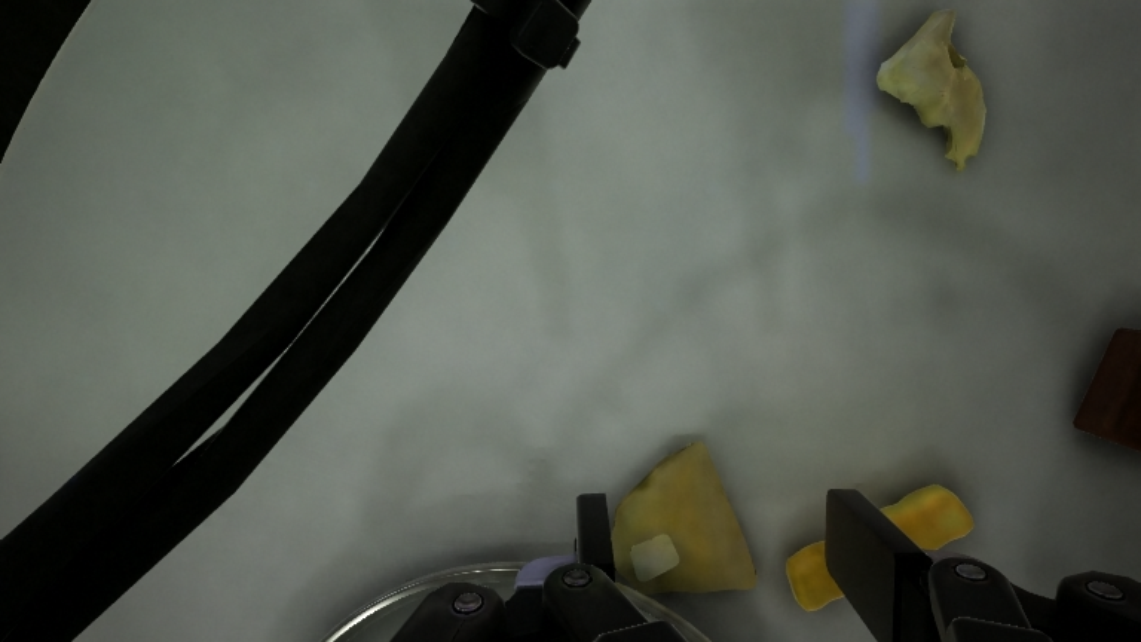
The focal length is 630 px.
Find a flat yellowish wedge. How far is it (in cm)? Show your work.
Position in the image: (664, 519)
Edge pixels: (647, 475), (696, 592)
Size in pixels = sqrt((696 - 647)**2 + (592 - 475)**2) = 127 px
Actual size ~ 4.0 cm
Distance = focal length * actual size / size in pixels = 630 * 4.0 / 127 = 19.8 cm
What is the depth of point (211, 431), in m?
0.190
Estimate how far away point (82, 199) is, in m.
0.182
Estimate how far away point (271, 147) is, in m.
0.180
